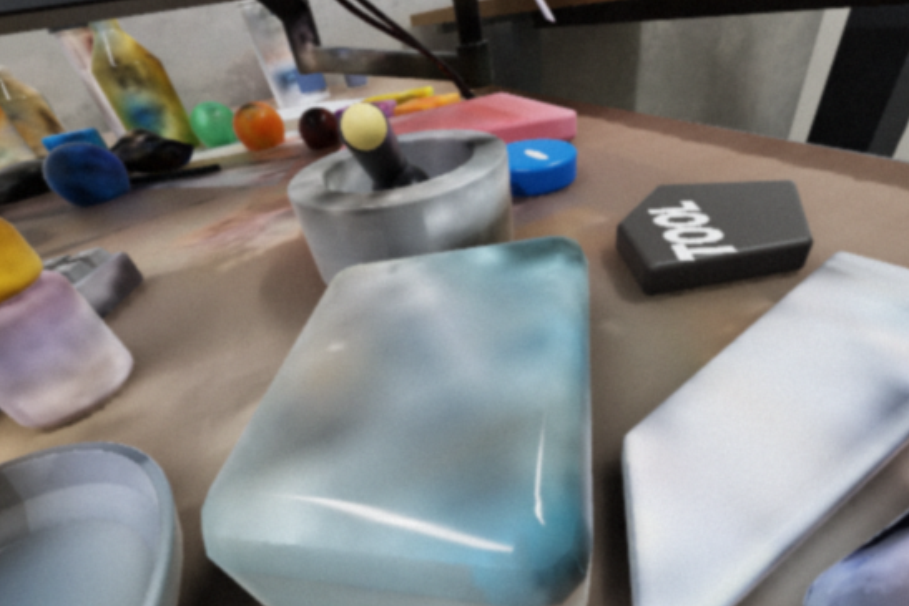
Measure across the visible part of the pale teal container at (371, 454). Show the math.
Actual span ≈ 7.0 cm
Edges: (232, 449), (591, 444)
Apparent span = sqrt((591 - 232)^2 + (449 - 444)^2) = 359 px
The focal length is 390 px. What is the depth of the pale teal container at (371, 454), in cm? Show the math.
Depth = focal length * actual span / apparent span = 390 * 7.0 / 359 = 7.6 cm
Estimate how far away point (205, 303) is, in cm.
20.3
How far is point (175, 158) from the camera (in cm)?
45.6
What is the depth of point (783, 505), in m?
0.080
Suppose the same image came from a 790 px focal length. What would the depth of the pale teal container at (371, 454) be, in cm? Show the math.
Depth = focal length * actual span / apparent span = 790 * 7.0 / 359 = 15.4 cm
